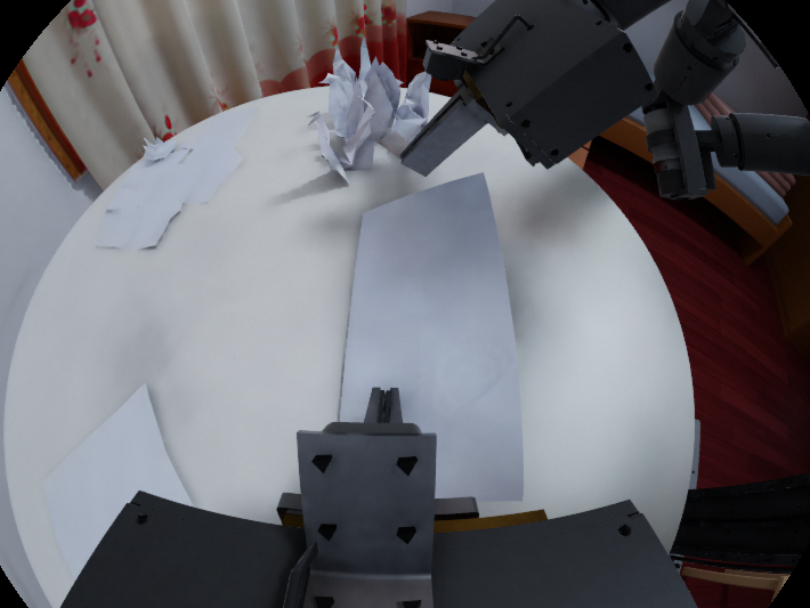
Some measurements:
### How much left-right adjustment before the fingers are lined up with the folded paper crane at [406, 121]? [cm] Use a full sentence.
Centering the tool tip on the folded paper crane at [406, 121] calls for a sideways translation of 1.5cm right.

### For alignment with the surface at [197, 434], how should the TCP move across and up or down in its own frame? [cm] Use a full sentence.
Lining the jaws up with the surface at [197, 434] requires a translation of 13.2cm left and 3.8cm down.

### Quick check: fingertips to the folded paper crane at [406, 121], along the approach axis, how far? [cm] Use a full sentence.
Projected onto the approach axis, the distance from the fingertips to the folded paper crane at [406, 121] comes to 19.5cm.

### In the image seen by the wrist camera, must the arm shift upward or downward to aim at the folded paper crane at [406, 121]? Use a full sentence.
In image space, the end effector points at the folded paper crane at [406, 121] after moving up.

